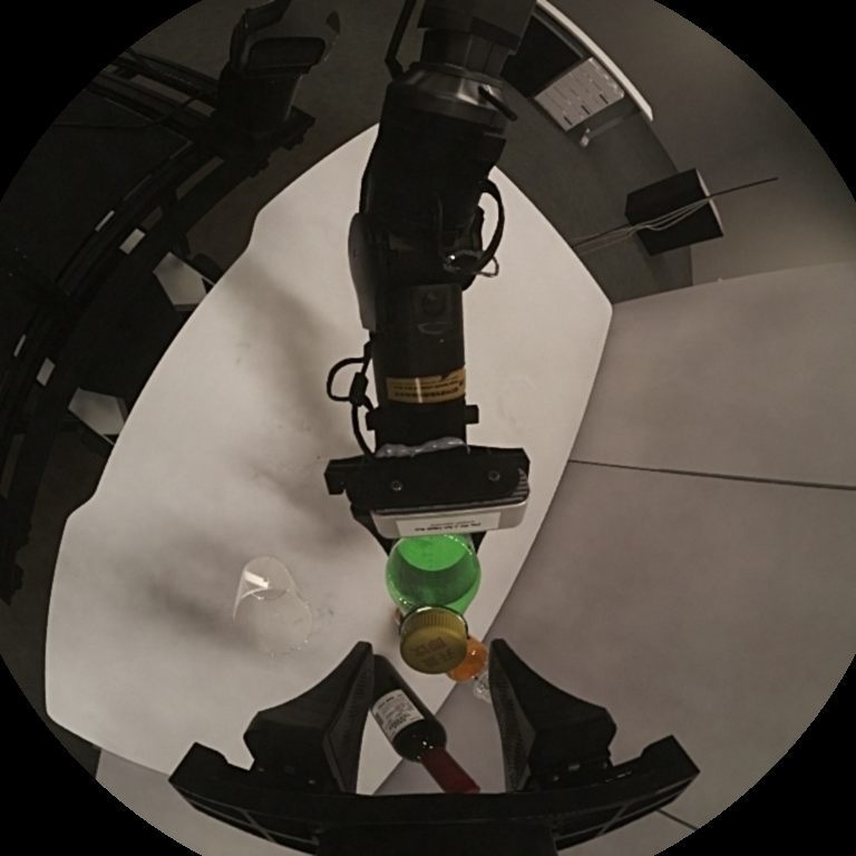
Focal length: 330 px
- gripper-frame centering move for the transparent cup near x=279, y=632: 14.7 cm left and 10.1 cm down
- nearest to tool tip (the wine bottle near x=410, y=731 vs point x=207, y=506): the wine bottle near x=410, y=731
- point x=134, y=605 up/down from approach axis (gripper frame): 9.9 cm down
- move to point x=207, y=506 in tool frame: 22.9 cm left, 1.7 cm up and 16.5 cm forward
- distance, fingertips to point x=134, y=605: 36.0 cm
